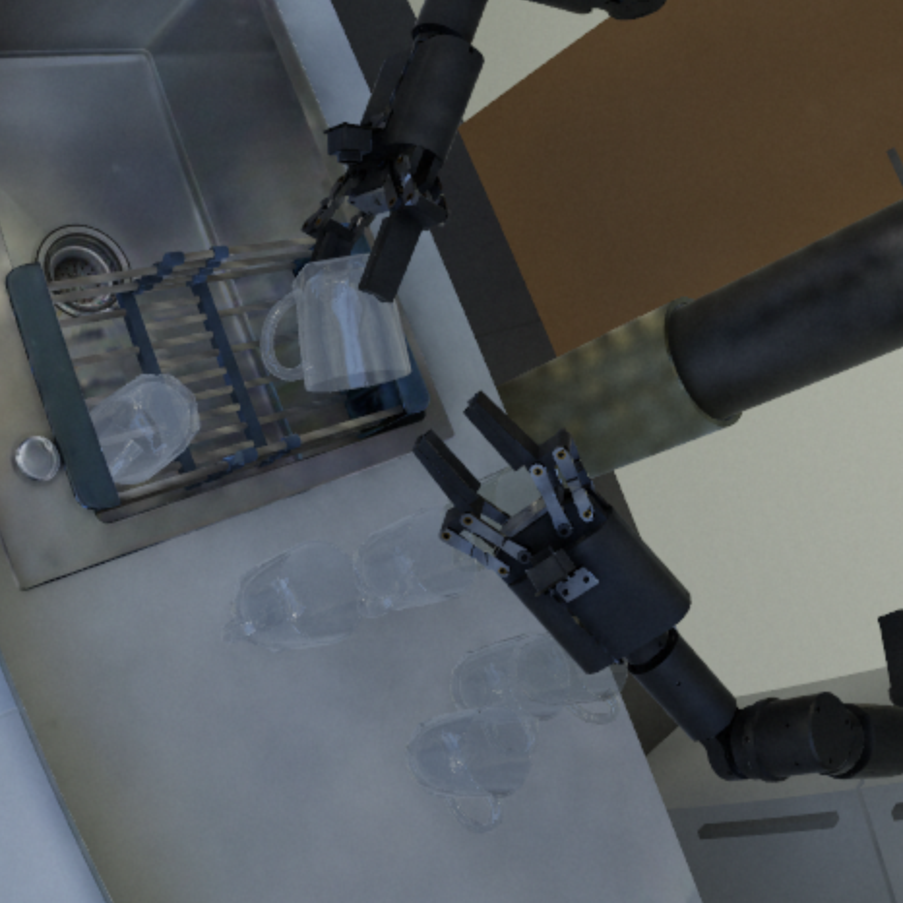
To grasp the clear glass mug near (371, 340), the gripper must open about 10 centimeters.
